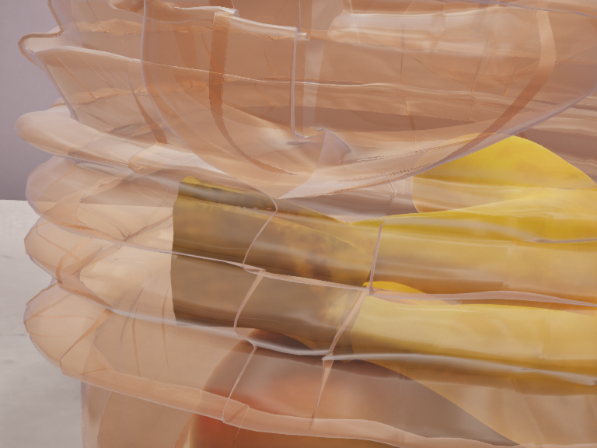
[request] Quick one: depth of the spot at [21, 2], in centimetres? Tell me briefly.
[reply] Relative to the camera, the spot at [21, 2] sits at a depth of 82.5cm.
[request] Quick one: depth of the spot at [1, 81], in centimetres? Tell me briefly.
[reply] Relative to the camera, the spot at [1, 81] sits at a depth of 83.2cm.
[request] Quick one: depth of the spot at [27, 27], in centimetres? Tell me briefly.
[reply] Relative to the camera, the spot at [27, 27] sits at a depth of 82.9cm.
[request] Quick one: depth of the spot at [51, 99], in centimetres? Tell me briefly.
[reply] Relative to the camera, the spot at [51, 99] sits at a depth of 84.2cm.
[request] Quick one: depth of the spot at [29, 397], in centimetres? Tell me briefly.
[reply] Relative to the camera, the spot at [29, 397] sits at a depth of 42.6cm.
[request] Quick one: depth of the spot at [3, 136], in centimetres? Tell me briefly.
[reply] Relative to the camera, the spot at [3, 136] sits at a depth of 83.9cm.
[request] Tell me the distance between the spot at [27, 27] and the spot at [3, 136]. Use centimetres. Tell me briefly.
[reply] The distance from the spot at [27, 27] to the spot at [3, 136] is 7.5cm.
[request] Depth of the spot at [19, 354] from the viewer, in centimetres? Tell me briefly.
[reply] The depth of the spot at [19, 354] is 47.2cm.
